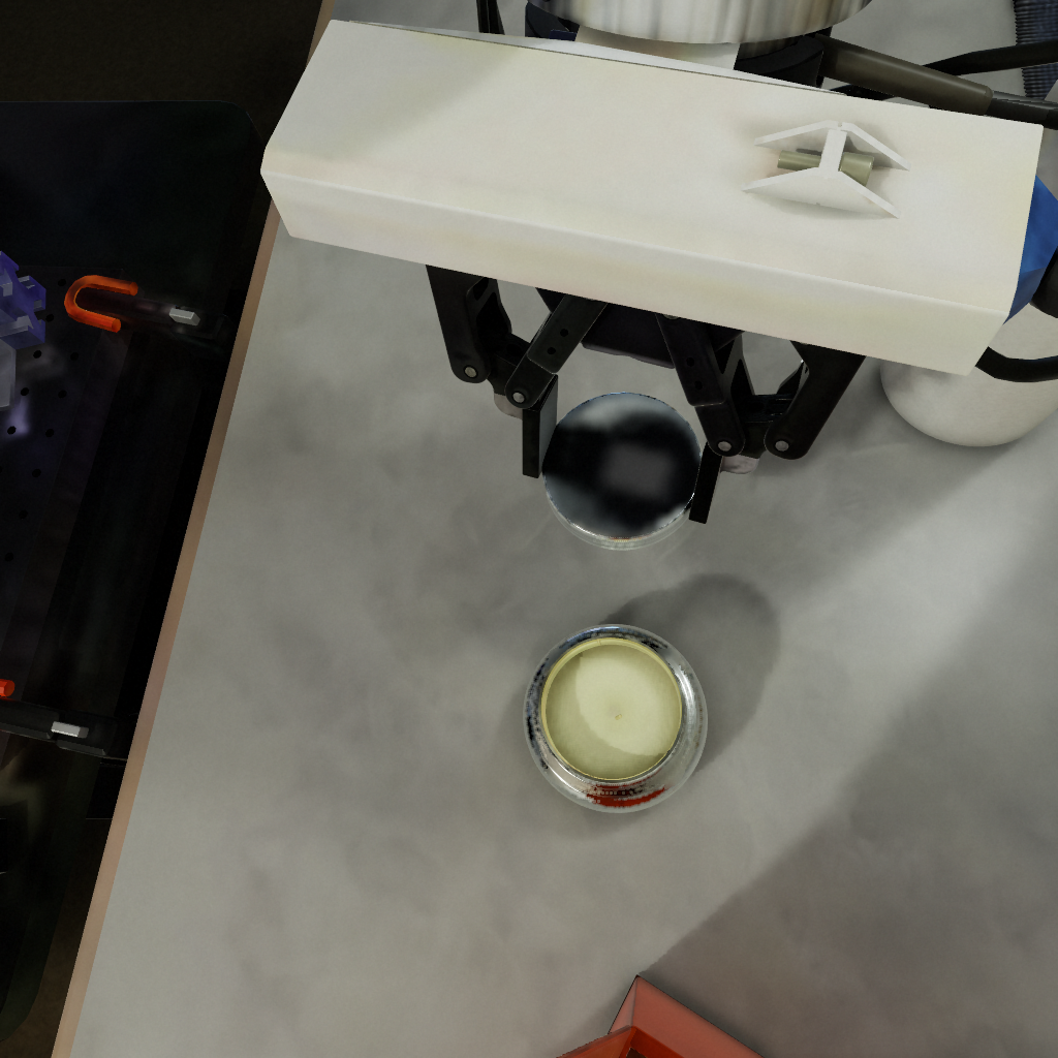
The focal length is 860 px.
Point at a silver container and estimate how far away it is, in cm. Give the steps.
Location: (641, 744)
Edge pixels: (615, 624), (615, 813)
Size in the image = 813 - 624 = 189 px
Physical size: about 7.8 cm
Depth = focal length * physical size / size in the image = 860 * 7.8 / 189 = 35.5 cm
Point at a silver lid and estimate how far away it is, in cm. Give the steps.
Location: (602, 454)
Edge pixels: (603, 547), (636, 393)
Size in the image = sqrt((636 - 603)^2 + (547 - 393)^2) = 157 px
Physical size: about 6.4 cm
Depth = focal length * physical size / size in the image = 860 * 6.4 / 157 = 35.1 cm
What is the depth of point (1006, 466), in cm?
41.5
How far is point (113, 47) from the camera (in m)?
1.677
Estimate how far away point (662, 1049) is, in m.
0.271
